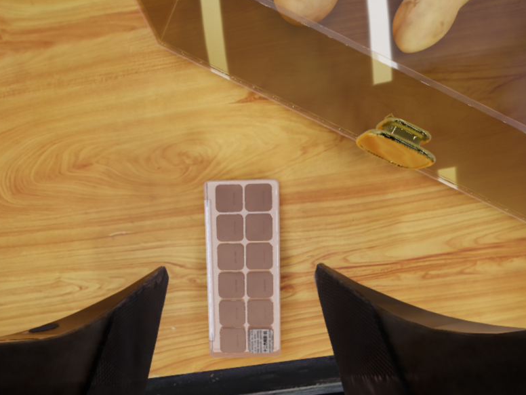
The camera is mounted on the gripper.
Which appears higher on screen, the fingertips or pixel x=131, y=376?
the fingertips
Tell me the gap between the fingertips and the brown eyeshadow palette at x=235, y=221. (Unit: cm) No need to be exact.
about 4 cm
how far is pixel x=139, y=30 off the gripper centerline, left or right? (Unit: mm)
left: 69 mm
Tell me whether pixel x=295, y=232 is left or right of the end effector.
right
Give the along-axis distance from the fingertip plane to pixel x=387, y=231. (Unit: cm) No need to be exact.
about 4 cm
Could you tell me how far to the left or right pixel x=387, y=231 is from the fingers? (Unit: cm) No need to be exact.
right: 11 cm
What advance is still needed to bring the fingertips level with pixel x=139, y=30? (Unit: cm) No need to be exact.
about 15 cm
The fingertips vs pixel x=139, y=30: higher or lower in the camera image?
lower
